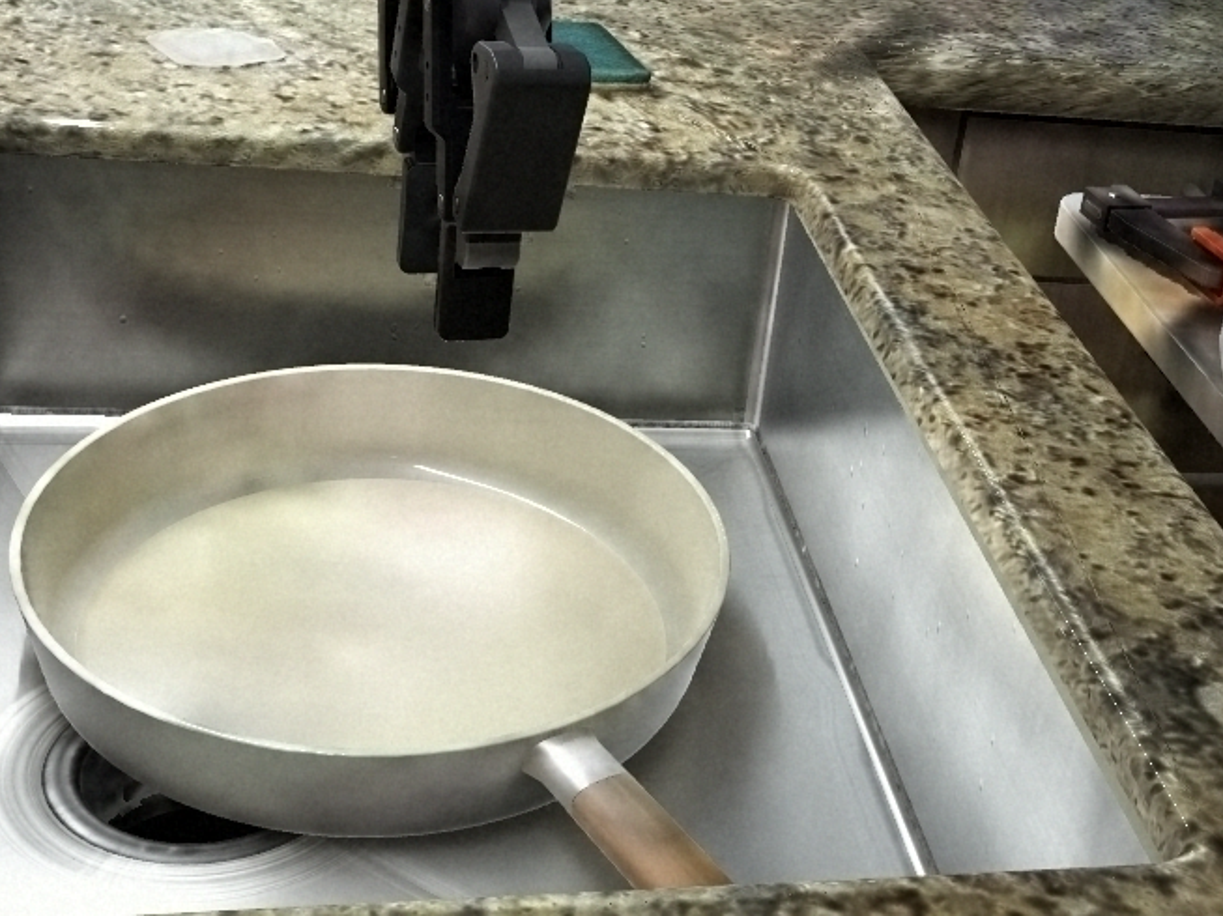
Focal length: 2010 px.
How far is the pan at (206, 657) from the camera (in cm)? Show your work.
Real span ≈ 28.2 cm
Opposite edges: (9, 541), (701, 654)
Apparent span = √((701 - 9)² + (654 - 541)²) = 701 px
Depth = focal length × real span / apparent span = 2010 × 28.2 / 701 = 80.9 cm
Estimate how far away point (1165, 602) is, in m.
0.688
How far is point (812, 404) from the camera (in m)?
0.965
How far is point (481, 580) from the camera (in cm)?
90.3
